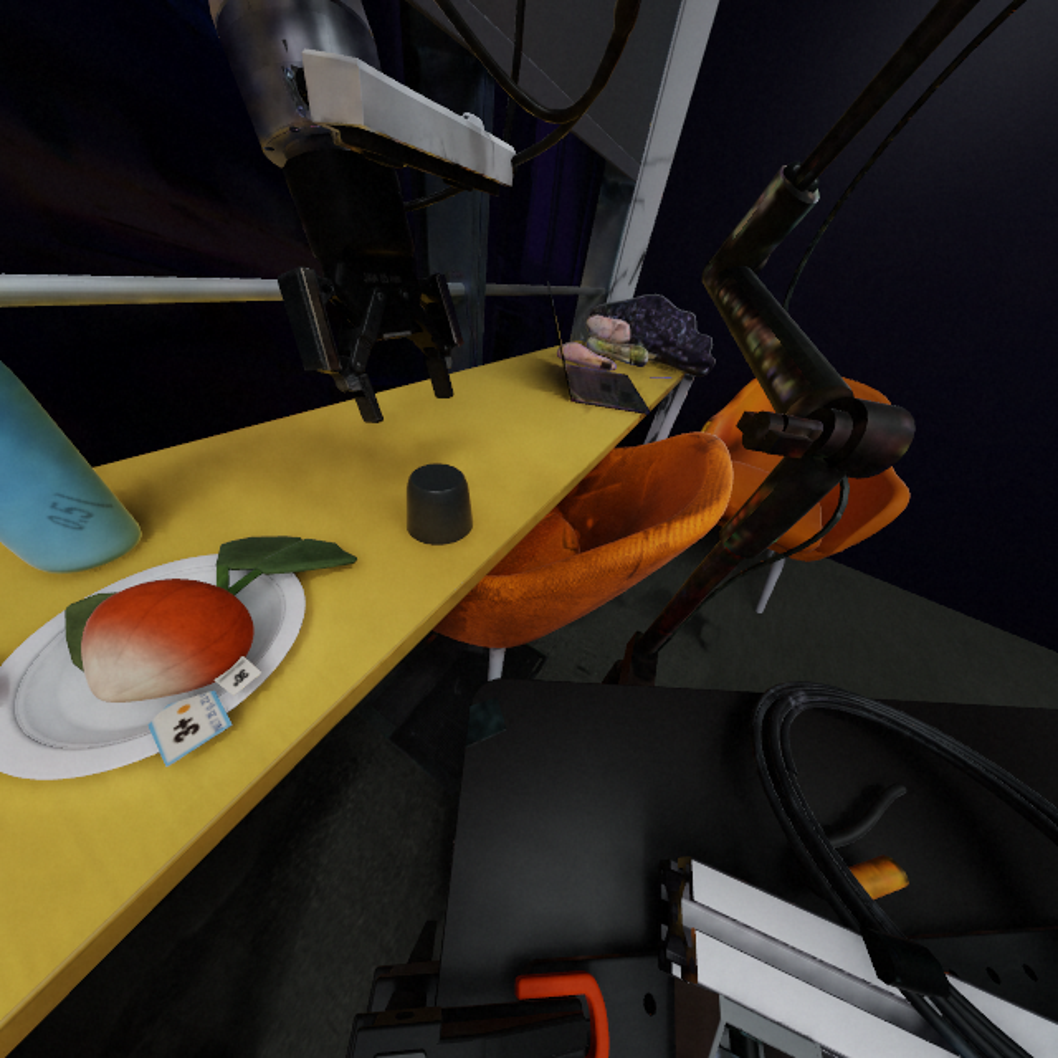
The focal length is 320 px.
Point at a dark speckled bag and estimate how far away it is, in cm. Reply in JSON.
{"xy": [667, 338], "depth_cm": 110.6}
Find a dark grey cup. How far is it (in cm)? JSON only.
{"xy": [442, 521], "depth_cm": 35.5}
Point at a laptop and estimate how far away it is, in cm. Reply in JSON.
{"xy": [587, 379], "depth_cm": 91.6}
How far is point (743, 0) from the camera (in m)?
1.013
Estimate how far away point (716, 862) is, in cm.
20.5
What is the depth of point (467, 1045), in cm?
12.1
